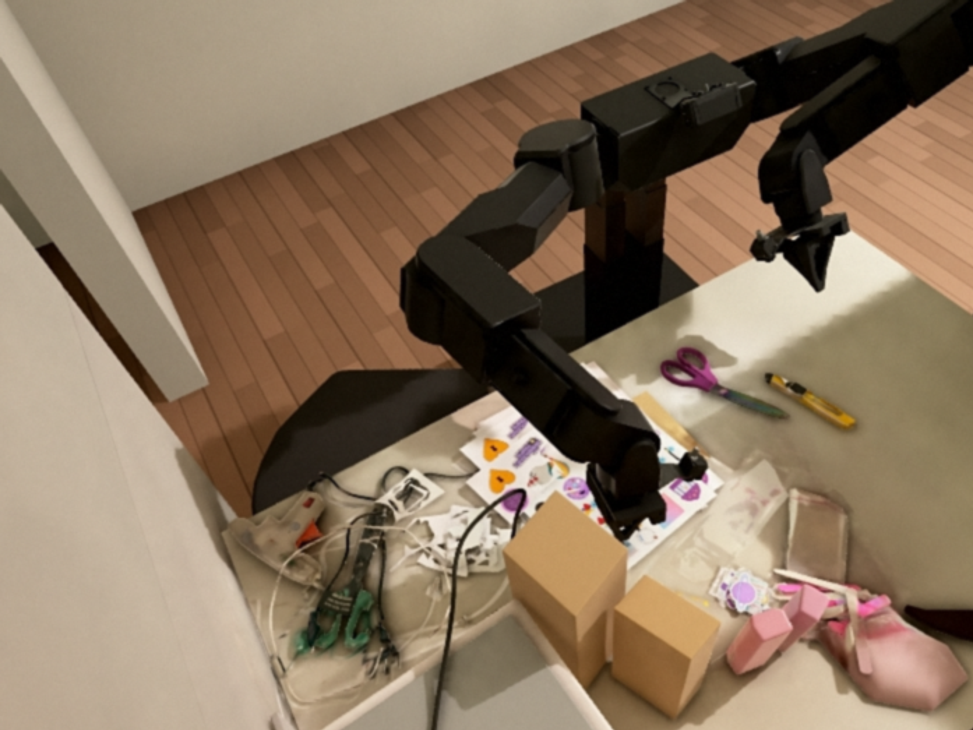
estimated depth of the blotchy white sheet @ (732, 504) (m):
1.032
width (the blotchy white sheet @ (732, 504)) (m):
0.072
